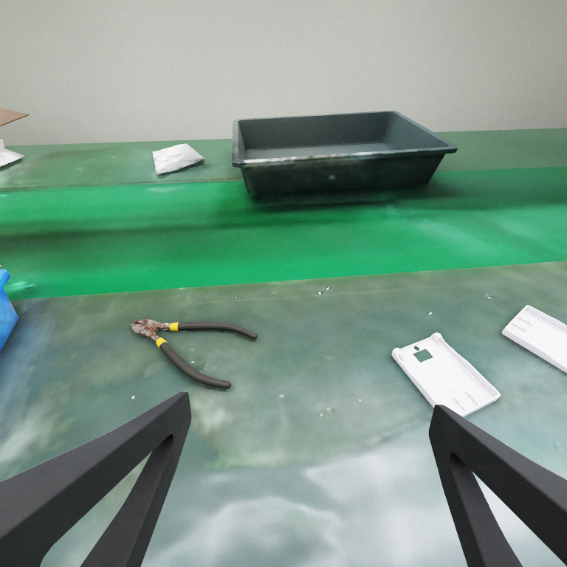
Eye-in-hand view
What's the distance to the black handled pliers at pixel (151,329) from the camera position?

14.0 inches

What's the distance to the white plastic casing at pixel (459,395) from the camera position?

11.9 inches

What's the distance to the spot at pixel (449,377) from the camera position?

12.4 inches

What's the distance to the spot at pixel (0,150) from the camera position?

32.4 inches

What's the distance to the spot at pixel (449,356) from the camera position?

13.2 inches

What's the distance to the spot at pixel (260,123) from the camera position?

33.1 inches

